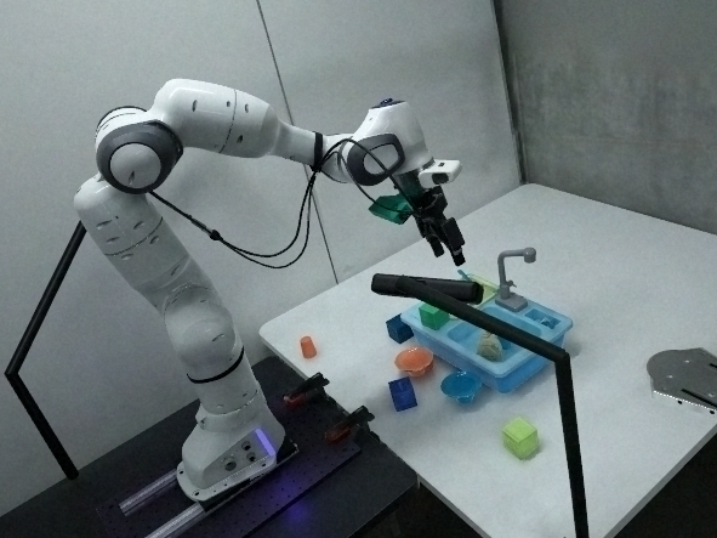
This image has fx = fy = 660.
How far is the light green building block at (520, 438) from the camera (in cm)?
135.6
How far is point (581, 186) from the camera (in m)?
2.387
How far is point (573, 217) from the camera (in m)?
2.277
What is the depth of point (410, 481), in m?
1.246
